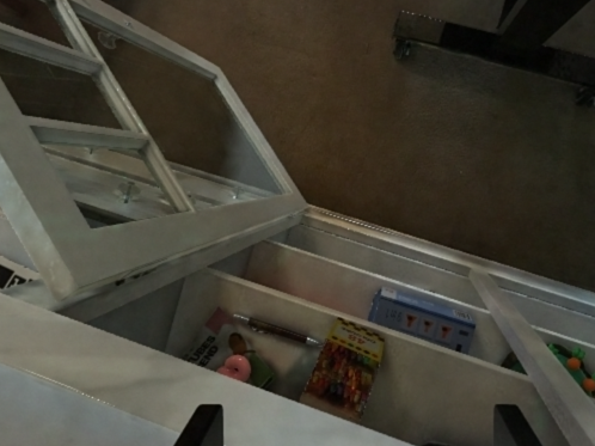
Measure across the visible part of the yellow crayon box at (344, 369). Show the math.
Real size ≈ 7.6 cm
Endpoints: (317, 359), (373, 380)
Size in pixels = sqrt((373 - 317)^2 + (380 - 359)^2) = 60 px
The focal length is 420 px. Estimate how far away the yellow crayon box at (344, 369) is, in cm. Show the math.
Depth = focal length * real size / size in pixels = 420 * 7.6 / 60 = 53.2 cm
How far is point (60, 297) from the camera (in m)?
0.364
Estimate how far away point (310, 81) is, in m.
1.341
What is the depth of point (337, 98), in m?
1.329
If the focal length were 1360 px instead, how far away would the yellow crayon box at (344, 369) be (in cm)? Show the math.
Depth = focal length * real size / size in pixels = 1360 * 7.6 / 60 = 172.3 cm
